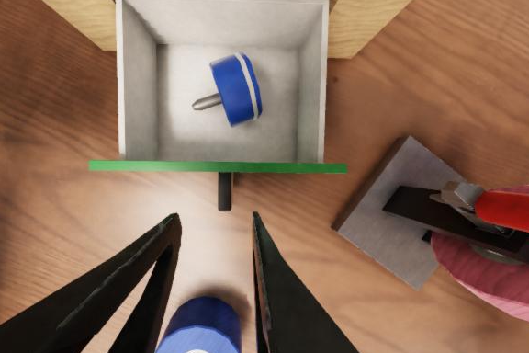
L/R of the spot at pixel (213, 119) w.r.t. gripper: Left.
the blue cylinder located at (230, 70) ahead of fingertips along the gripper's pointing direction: 6.8 cm.
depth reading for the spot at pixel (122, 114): 11.3 cm.
